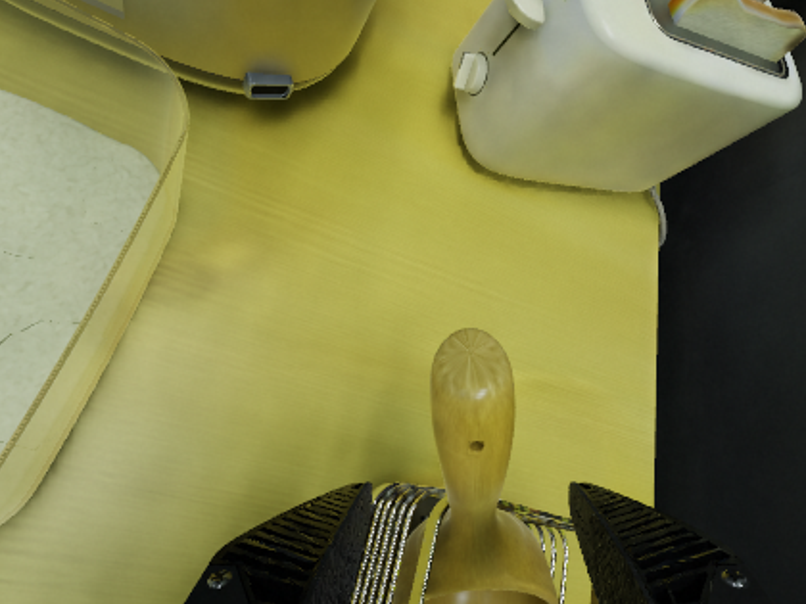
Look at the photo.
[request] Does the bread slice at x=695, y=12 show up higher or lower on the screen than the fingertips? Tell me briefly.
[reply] The bread slice at x=695, y=12 is higher in the picture.
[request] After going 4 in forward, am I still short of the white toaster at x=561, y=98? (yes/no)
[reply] Yes
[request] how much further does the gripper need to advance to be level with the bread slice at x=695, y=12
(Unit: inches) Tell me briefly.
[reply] The bread slice at x=695, y=12: 7.1 in.
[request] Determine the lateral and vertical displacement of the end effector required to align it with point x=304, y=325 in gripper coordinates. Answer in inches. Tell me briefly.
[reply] Shift 4.0 in to the left and 0.6 in up.
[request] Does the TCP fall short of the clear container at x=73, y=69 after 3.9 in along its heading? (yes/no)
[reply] No
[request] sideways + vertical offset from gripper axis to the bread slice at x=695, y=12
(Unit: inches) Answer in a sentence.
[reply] The gripper should go 5.8 in to the right and 8.4 in up.
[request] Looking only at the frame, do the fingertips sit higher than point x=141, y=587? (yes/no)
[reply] Yes.
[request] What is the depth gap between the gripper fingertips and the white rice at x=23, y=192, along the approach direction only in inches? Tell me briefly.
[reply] Still 3.3 in.
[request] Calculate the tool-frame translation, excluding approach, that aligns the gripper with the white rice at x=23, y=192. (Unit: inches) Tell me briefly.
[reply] Go 8.3 in to the left and 3.8 in up.
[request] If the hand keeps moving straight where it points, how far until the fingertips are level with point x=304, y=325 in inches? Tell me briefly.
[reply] 6.0 in along the approach axis.
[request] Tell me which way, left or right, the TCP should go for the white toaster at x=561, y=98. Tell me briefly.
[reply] I'd say right.
